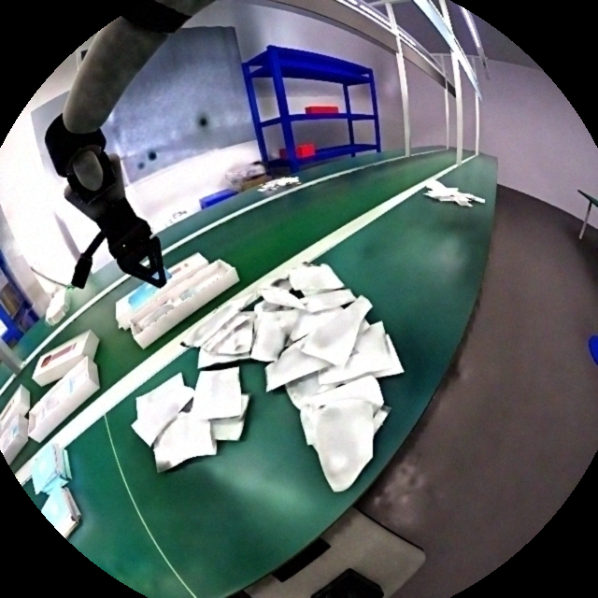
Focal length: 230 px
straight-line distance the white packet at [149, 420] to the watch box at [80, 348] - 29 cm
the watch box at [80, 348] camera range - 31 cm
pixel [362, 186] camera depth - 86 cm
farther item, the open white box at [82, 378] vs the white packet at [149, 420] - The open white box
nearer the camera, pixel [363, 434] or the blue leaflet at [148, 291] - Pixel [363, 434]
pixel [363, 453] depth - 17 cm
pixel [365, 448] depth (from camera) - 17 cm
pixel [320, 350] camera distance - 25 cm
